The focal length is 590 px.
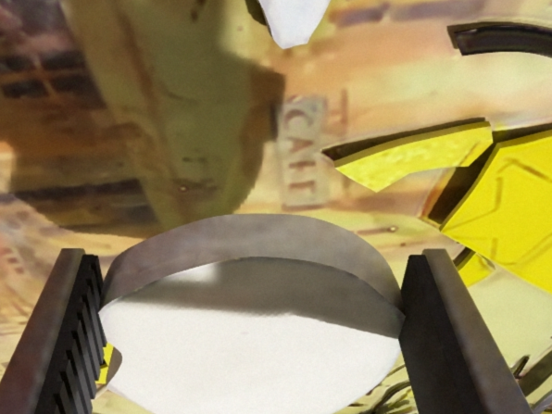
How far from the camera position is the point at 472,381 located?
0.095 metres

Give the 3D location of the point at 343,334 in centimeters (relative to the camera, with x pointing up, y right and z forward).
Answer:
(-2.7, 1.4, 12.4)

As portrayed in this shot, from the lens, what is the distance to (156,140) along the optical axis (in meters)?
0.163

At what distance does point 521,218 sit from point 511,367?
0.106m

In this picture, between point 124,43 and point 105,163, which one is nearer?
point 124,43

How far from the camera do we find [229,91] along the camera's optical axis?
0.152 meters

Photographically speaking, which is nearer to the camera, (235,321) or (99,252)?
(235,321)

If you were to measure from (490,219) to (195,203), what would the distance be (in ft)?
0.296

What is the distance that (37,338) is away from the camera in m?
0.095

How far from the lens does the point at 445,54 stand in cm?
14.8

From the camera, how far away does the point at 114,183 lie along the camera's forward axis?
0.570ft

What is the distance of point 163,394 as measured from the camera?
0.453 feet

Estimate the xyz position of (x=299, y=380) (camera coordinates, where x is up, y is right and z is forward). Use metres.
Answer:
(-0.040, 0.005, 0.136)

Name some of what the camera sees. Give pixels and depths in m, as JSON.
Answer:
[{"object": "small yellow foam scrap", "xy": [466, 147], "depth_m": 0.165}, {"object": "yellow foam scrap sheet", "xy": [509, 212], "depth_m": 0.182}, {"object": "long black strip", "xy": [537, 41], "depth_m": 0.145}]

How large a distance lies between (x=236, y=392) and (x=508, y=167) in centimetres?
9.6

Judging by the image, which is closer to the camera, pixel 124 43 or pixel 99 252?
pixel 124 43

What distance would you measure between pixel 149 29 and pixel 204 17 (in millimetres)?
14

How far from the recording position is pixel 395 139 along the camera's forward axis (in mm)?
167
